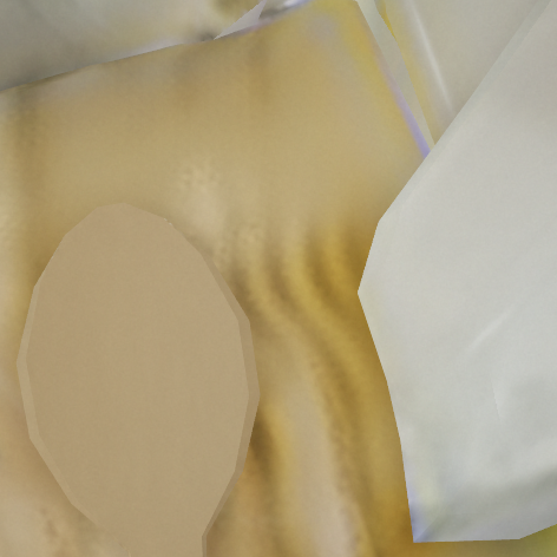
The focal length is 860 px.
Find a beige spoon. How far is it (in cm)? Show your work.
Pixel: (144, 437)
Endpoints: (23, 404), (248, 446)
Size in the image = sqrt((248 - 23)**2 + (446 - 404)**2) = 229 px
Actual size ~ 2.9 cm
Distance = focal length * actual size / size in the image = 860 * 2.9 / 229 = 10.9 cm
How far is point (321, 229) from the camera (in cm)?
12.3
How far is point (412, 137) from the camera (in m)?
0.130
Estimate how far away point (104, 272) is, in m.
0.117
